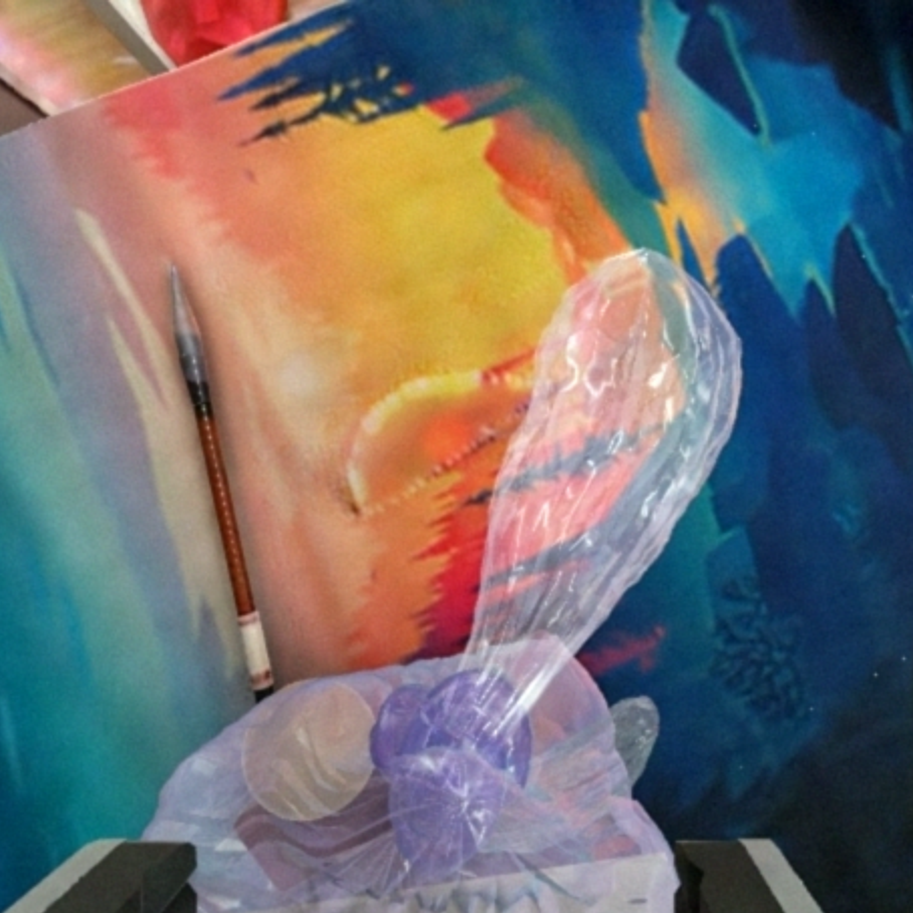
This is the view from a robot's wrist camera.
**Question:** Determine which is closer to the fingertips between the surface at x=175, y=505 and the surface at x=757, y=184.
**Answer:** the surface at x=175, y=505

